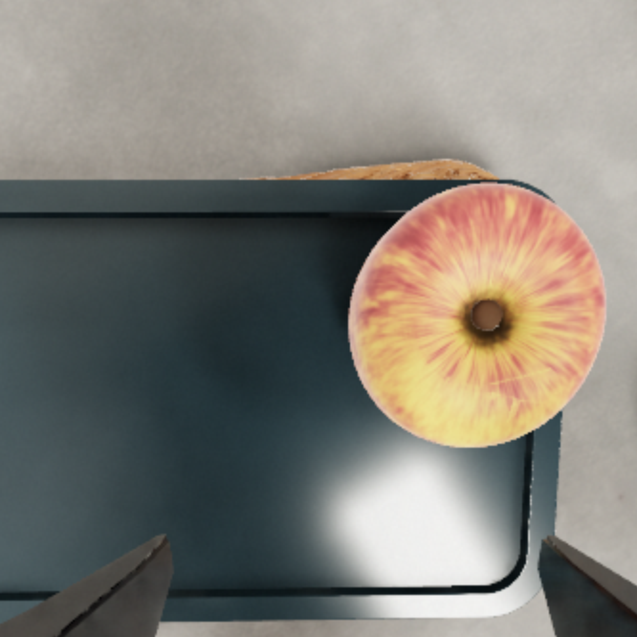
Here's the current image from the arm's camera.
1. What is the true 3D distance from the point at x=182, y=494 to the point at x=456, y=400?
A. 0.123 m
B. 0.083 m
A
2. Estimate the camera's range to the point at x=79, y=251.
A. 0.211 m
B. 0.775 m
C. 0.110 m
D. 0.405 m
A
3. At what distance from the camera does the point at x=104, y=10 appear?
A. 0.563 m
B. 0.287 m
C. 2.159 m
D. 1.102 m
B
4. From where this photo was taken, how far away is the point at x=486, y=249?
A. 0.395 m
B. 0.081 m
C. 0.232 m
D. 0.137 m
D
